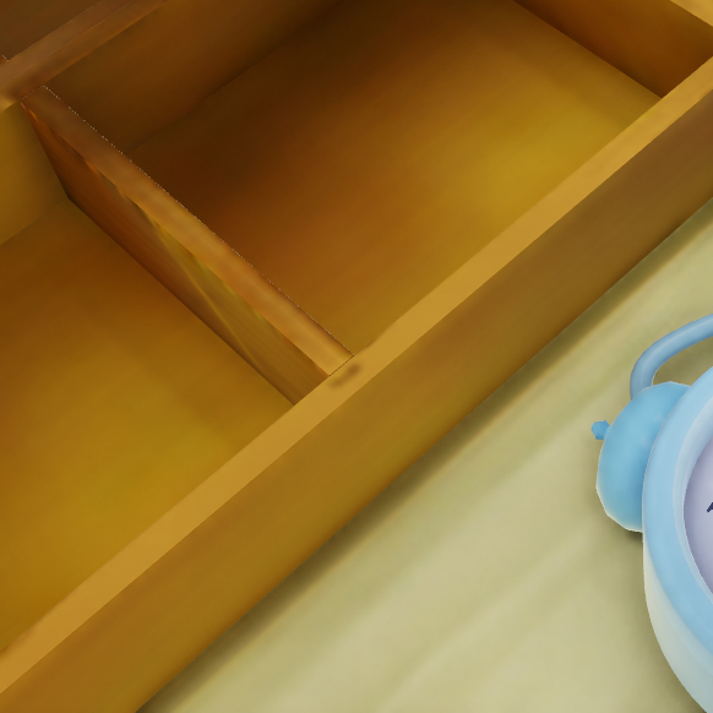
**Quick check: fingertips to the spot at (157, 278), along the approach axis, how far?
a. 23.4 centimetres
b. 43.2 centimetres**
a

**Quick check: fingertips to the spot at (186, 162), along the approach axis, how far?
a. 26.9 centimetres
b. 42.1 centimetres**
a

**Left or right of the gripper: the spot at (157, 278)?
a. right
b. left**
b

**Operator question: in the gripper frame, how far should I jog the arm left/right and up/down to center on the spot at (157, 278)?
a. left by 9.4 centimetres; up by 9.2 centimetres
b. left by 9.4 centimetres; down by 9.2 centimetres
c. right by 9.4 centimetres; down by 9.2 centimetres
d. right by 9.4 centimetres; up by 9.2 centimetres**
b

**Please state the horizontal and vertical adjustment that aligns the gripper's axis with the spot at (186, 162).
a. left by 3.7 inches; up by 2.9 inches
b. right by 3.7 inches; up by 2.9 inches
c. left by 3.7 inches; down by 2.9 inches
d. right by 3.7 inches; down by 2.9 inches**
c

